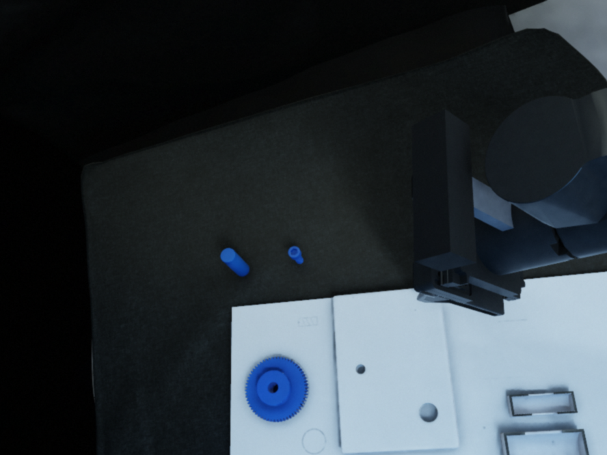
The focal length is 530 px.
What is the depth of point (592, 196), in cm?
26.2
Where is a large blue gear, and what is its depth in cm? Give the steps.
Pixel: (268, 370)
Endpoints: (257, 414), (296, 363)
Size in the image = √((296 - 257)² + (414 - 363)²) = 64 px
Real size ≈ 6.1 cm
Depth = focal length · real size / size in the image = 530 · 6.1 / 64 = 50.5 cm
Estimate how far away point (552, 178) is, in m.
0.254
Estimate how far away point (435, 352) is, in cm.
49.6
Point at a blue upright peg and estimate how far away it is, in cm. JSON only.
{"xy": [238, 264], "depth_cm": 55.0}
